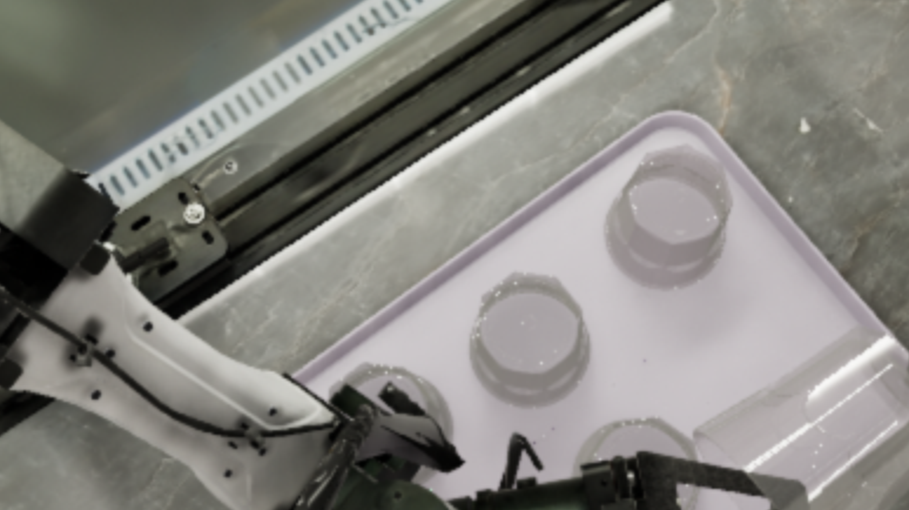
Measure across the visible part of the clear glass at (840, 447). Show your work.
Physical size ≈ 7.0 cm
Opposite edges: (775, 382), (894, 501)
Apparent size = √((894 − 775)² + (501 − 382)²) = 168 px
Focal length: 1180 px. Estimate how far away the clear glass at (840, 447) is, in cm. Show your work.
Depth = focal length × physical size ÷ apparent size = 1180 × 7.0 ÷ 168 = 49.2 cm
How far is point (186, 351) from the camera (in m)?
0.481
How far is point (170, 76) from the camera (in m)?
0.891
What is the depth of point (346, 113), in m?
0.871
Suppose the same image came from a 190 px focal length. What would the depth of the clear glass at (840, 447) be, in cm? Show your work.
Depth = focal length × physical size ÷ apparent size = 190 × 7.0 ÷ 168 = 7.9 cm
